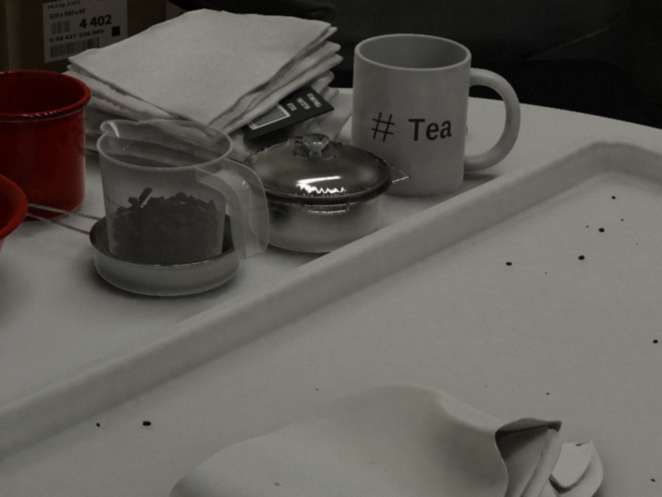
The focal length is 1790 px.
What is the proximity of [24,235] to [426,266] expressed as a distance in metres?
0.265

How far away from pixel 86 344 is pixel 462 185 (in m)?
0.354

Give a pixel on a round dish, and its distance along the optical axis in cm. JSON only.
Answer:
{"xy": [158, 280], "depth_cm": 108.7}

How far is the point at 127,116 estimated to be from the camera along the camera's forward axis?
4.091 ft

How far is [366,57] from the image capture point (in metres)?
1.272

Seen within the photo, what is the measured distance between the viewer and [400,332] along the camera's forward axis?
1050mm

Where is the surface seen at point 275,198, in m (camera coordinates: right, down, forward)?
(-0.036, -0.032, 1.145)

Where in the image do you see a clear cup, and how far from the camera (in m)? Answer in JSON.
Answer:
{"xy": [176, 179], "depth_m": 1.061}

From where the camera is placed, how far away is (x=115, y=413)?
3.110 ft

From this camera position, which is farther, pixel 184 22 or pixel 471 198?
pixel 184 22

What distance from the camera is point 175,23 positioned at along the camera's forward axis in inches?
53.17

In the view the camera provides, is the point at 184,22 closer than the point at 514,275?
No

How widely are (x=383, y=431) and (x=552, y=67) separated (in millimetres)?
1333

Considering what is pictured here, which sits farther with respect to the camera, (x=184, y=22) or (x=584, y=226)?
(x=184, y=22)

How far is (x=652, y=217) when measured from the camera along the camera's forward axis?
4.006 feet

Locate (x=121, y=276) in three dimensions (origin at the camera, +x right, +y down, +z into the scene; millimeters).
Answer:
(-128, 17, 1094)

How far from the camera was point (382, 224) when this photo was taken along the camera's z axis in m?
1.208

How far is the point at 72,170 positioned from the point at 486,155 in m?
0.298

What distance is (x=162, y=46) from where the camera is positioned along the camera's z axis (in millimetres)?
1317

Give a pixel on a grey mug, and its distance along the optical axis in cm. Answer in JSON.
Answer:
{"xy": [412, 130], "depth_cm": 123.0}

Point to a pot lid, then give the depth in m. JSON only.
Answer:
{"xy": [318, 164], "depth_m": 1.159}

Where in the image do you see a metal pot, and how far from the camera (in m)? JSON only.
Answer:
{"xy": [359, 193], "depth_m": 1.146}

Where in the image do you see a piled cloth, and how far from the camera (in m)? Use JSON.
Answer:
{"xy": [315, 66], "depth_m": 1.306}
